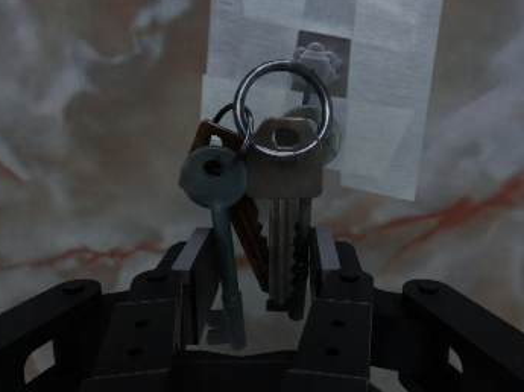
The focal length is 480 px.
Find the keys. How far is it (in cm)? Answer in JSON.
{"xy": [240, 175], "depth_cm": 14.8}
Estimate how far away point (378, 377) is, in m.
0.281
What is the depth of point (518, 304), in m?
0.251
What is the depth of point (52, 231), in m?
0.246
